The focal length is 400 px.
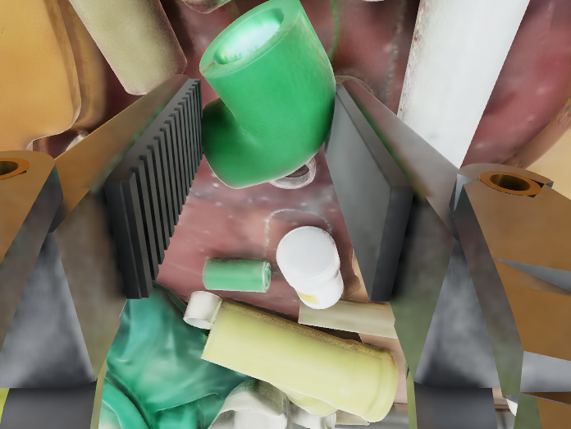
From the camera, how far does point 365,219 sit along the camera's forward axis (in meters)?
0.07

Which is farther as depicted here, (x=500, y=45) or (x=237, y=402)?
(x=237, y=402)

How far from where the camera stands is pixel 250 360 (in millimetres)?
301

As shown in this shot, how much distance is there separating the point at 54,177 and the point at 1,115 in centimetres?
16.0

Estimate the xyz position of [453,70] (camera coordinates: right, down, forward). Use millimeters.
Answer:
(46, -40, 110)

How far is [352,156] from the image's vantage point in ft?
0.25

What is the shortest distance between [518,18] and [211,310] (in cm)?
27.7

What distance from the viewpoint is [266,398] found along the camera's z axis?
343 millimetres

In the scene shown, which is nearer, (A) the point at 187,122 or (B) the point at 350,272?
(A) the point at 187,122

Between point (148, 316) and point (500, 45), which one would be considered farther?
point (148, 316)

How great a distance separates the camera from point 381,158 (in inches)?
2.43

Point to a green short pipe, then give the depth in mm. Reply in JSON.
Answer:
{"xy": [229, 277], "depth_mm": 258}

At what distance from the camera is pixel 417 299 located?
0.05 meters

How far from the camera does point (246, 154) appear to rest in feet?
0.34

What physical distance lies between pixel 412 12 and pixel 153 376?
0.32 metres

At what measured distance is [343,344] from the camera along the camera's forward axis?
32.3 cm

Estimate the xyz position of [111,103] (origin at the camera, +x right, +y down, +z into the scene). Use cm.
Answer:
(-7.5, -4.8, 17.3)

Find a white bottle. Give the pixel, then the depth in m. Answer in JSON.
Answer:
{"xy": [304, 265], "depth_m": 0.211}

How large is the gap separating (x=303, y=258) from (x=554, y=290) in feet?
0.61

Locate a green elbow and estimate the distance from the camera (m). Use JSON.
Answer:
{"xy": [283, 48], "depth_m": 0.081}
